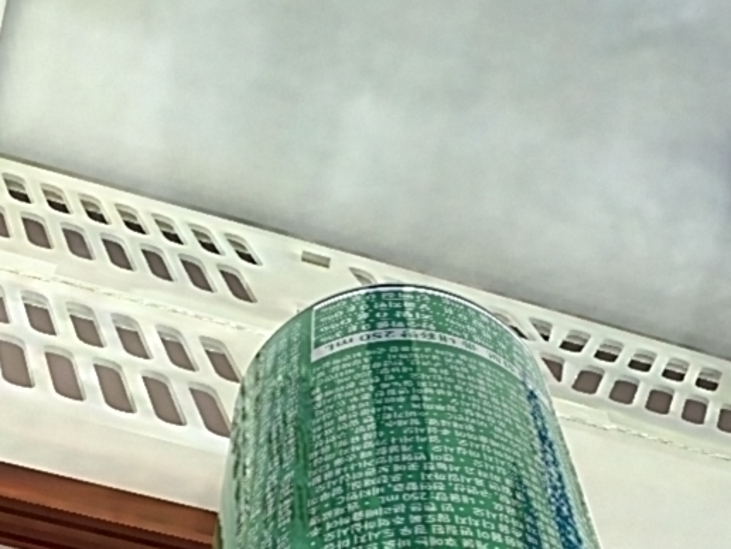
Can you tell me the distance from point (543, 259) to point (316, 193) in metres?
0.08

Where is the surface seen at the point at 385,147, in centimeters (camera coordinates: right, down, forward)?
(0.6, -3.9, 45.3)

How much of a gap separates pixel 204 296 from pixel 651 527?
0.436 ft

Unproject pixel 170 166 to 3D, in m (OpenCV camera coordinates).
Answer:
(-0.060, -0.033, 0.455)

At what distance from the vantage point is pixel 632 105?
0.45m

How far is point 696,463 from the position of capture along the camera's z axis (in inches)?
14.99

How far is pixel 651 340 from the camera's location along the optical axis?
1.523 feet

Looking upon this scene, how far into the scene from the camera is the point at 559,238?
0.46 meters

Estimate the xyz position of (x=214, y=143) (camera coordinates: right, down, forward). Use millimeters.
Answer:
(-46, -40, 452)

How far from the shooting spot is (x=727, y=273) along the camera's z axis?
46.7 cm

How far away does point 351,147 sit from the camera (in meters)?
0.45

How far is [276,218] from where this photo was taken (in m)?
0.46

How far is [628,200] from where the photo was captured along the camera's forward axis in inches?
18.07

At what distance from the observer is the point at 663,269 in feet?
1.53
